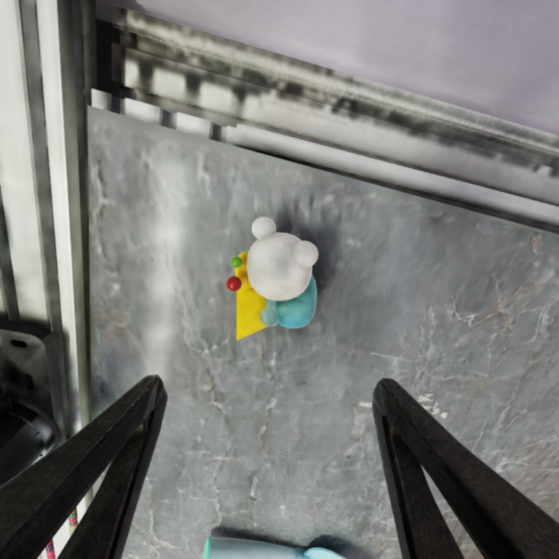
- forward reach from the jaw tips to pixel x=107, y=290: 9.0 cm
- offset from gripper axis to pixel x=392, y=127: right: 8.4 cm, up: 9.1 cm
- planar TCP move to pixel x=25, y=17: left: 12.6 cm, up: 13.9 cm
